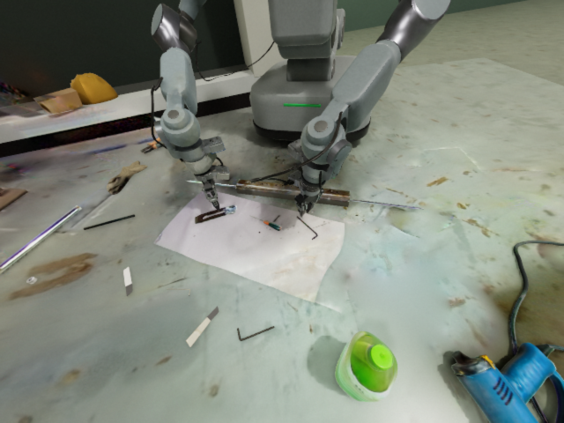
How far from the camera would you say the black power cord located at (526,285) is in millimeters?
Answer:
532
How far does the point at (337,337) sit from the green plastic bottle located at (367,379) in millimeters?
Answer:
195
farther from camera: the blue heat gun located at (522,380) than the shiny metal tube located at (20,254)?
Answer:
no
